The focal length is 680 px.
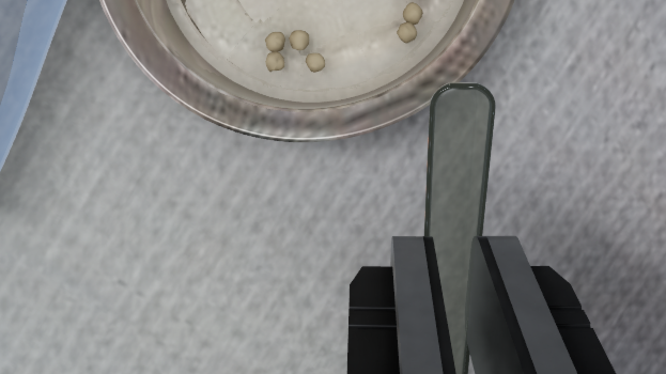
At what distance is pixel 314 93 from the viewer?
0.750ft

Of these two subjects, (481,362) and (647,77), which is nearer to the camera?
(481,362)

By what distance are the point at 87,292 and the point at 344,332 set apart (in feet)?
0.319

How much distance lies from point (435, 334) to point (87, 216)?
19.4 centimetres

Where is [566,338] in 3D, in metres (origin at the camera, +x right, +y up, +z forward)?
(0.033, -0.021, 0.095)

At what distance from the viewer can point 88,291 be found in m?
0.256

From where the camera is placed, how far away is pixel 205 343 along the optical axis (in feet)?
0.840

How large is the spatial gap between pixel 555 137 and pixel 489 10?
0.064m

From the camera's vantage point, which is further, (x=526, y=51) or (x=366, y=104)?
(x=526, y=51)

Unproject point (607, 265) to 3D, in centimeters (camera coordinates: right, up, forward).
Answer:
(10.2, -2.9, 25.0)

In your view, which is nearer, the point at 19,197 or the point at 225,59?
the point at 225,59

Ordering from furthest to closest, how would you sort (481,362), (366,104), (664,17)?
1. (664,17)
2. (366,104)
3. (481,362)

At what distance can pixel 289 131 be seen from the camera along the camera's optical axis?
0.693 ft

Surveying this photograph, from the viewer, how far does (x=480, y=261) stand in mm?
109

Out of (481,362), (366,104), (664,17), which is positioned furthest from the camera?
(664,17)

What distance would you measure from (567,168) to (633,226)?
33 mm

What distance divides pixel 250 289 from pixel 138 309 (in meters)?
0.043

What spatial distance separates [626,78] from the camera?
0.245m

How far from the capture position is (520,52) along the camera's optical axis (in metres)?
0.246

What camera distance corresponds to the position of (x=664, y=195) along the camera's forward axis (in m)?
0.248

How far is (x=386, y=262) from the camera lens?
0.827ft

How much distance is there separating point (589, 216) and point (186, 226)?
0.489 ft

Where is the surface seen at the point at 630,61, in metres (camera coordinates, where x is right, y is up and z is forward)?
(0.109, 0.046, 0.245)
